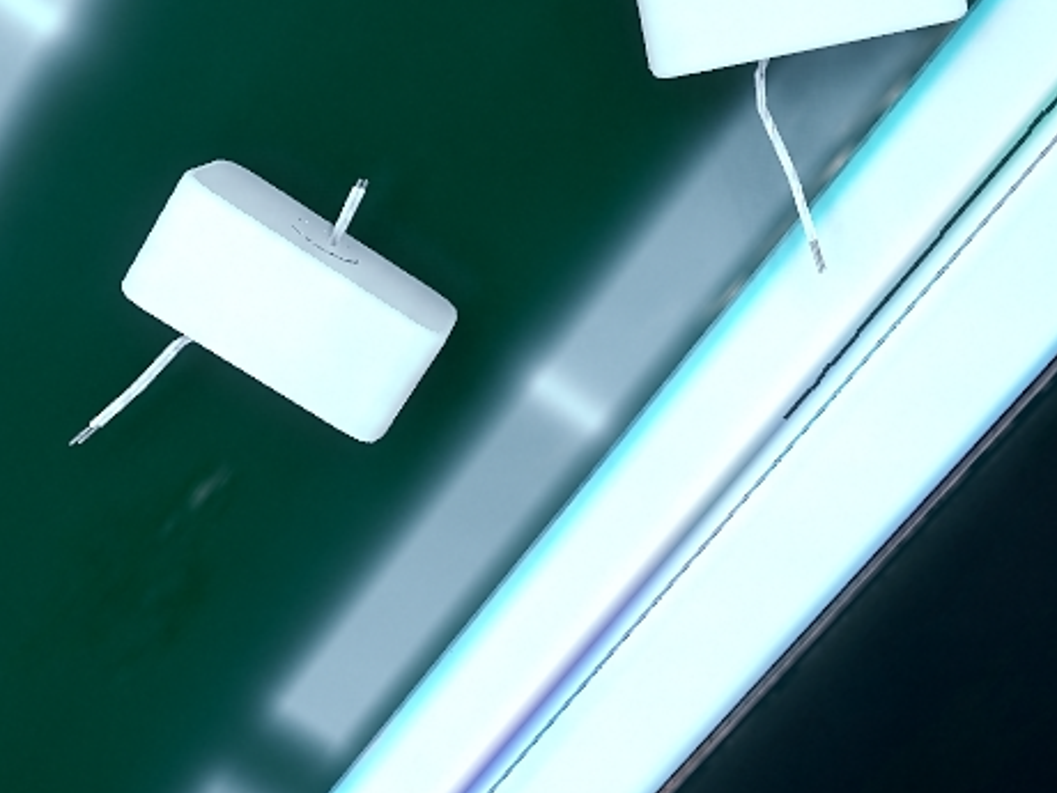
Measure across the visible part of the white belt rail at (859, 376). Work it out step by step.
Physical size: about 4.3 cm
Edge pixels: (750, 275), (955, 464)
Size in pixels = sqrt((955 - 750)^2 + (464 - 275)^2) = 279 px
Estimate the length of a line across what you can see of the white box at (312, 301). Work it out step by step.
Physical size: about 4.0 cm
Edge pixels: (137, 303), (447, 301)
Size in pixels = sqrt((447 - 137)^2 + (303 - 301)^2) = 310 px
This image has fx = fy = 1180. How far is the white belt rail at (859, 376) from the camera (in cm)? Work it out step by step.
Depth = focal length * physical size / size in pixels = 1180 * 4.3 / 279 = 18.2 cm
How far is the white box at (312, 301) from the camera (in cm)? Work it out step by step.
Depth = focal length * physical size / size in pixels = 1180 * 4.0 / 310 = 15.2 cm
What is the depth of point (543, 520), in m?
0.183
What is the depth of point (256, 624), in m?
0.188
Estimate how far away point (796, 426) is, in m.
0.175
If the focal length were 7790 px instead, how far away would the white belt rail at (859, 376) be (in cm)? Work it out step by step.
Depth = focal length * physical size / size in pixels = 7790 * 4.3 / 279 = 120.1 cm
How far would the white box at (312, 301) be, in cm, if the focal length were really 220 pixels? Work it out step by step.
Depth = focal length * physical size / size in pixels = 220 * 4.0 / 310 = 2.8 cm
